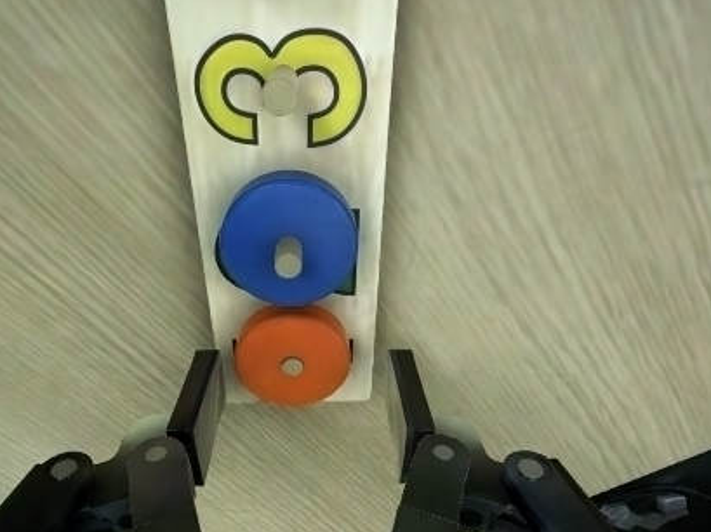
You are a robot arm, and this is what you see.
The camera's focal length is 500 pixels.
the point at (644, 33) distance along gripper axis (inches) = 0.7
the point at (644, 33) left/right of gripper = right
